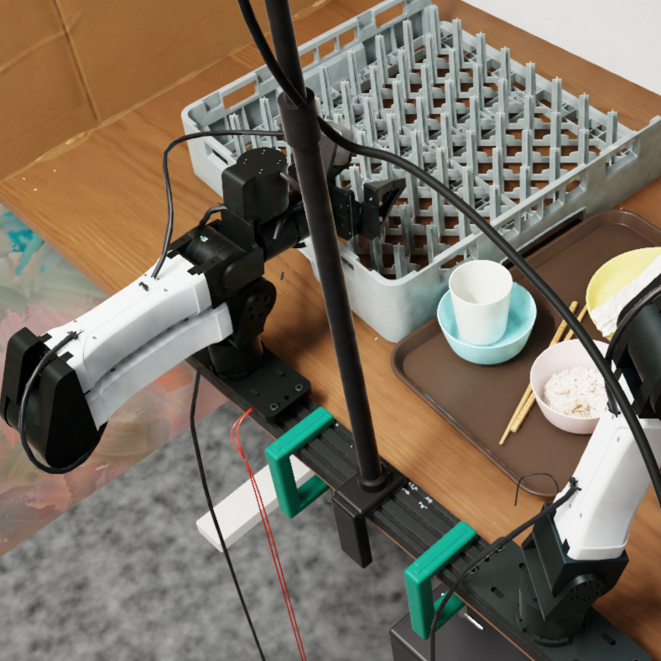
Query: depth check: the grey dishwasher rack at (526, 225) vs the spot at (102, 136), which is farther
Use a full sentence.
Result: Of the pair the grey dishwasher rack at (526, 225) and the spot at (102, 136), the one farther out is the spot at (102, 136).
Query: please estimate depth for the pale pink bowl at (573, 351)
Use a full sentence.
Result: Along the camera's viewing axis, the pale pink bowl at (573, 351) is 1.47 metres out.
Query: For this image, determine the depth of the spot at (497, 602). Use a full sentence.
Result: Measured from the camera, the spot at (497, 602) is 1.25 metres away.
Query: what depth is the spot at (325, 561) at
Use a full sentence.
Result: The camera is separated from the spot at (325, 561) by 2.24 metres.
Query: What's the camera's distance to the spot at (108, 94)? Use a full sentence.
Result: The depth of the spot at (108, 94) is 1.92 metres.
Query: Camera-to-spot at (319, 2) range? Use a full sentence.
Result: The distance between the lens and the spot at (319, 2) is 2.09 metres.
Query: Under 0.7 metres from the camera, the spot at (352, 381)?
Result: nope
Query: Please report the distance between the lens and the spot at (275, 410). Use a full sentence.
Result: The estimated depth of the spot at (275, 410) from the camera is 1.45 metres.
